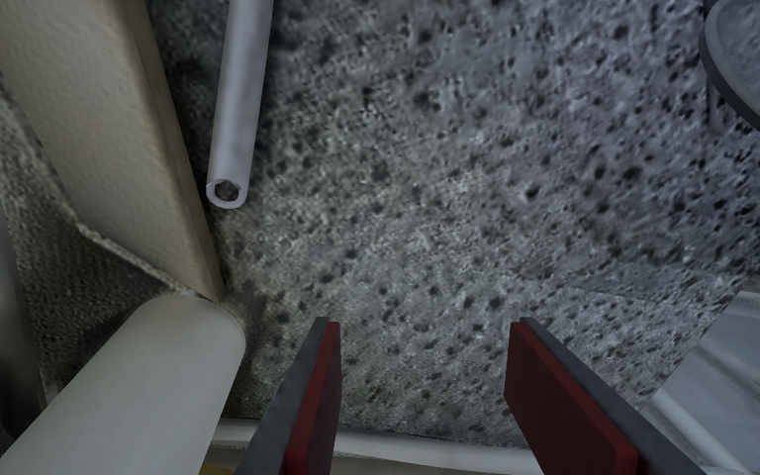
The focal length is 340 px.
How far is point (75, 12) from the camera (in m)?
0.12
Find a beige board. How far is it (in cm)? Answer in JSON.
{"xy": [101, 93], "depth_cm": 13.6}
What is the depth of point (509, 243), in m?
0.21
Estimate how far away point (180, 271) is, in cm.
18.6
